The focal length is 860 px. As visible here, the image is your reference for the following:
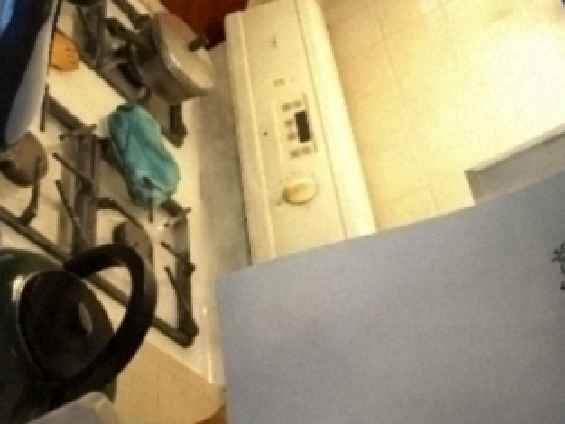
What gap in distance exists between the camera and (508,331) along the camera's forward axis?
0.761 metres

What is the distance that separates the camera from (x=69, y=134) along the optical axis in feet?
3.691

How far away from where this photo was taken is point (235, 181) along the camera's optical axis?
1440 mm

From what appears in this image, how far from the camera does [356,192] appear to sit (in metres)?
1.292

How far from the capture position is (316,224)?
4.134ft

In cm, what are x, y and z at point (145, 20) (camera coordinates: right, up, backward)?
(-24.9, 34.7, -154.2)

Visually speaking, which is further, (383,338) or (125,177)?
(125,177)

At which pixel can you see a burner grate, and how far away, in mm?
(78, 228), 1046 mm

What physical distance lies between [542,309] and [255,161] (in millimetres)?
684

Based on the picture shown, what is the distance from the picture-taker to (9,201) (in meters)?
1.039

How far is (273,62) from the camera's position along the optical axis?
1.513 meters

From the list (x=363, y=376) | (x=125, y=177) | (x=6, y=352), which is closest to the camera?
(x=6, y=352)

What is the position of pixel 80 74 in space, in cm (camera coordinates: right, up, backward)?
(-30.7, 20.9, -127.9)

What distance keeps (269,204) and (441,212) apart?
249 millimetres

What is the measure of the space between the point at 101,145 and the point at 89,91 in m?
0.113

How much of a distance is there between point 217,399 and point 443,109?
1.911 feet

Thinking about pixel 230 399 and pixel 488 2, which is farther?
pixel 488 2

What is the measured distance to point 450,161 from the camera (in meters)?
1.333
